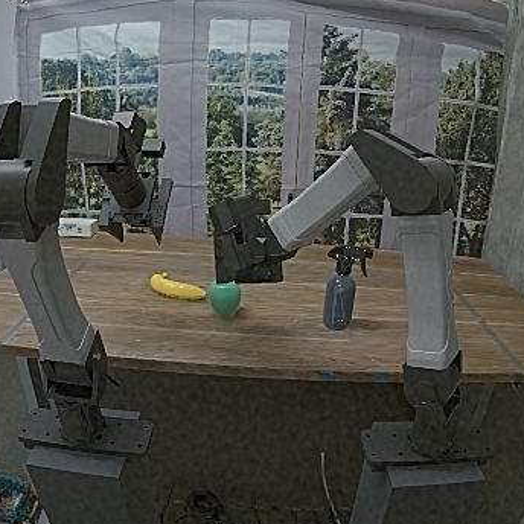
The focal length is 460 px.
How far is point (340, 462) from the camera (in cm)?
177.1
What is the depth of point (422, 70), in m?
1.32
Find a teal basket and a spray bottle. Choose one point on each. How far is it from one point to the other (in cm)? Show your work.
Teal basket: pixel (0, 511), depth ≈ 118.9 cm
Spray bottle: pixel (337, 296), depth ≈ 92.1 cm
Gap across the image ≈ 136.9 cm
Depth gap = 118.9 − 92.1 = 26.8 cm
Straight-line distance = √(gap across the image² + depth gap²) = √(136.9² + 26.8²) = 139.5 cm
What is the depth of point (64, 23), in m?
1.08
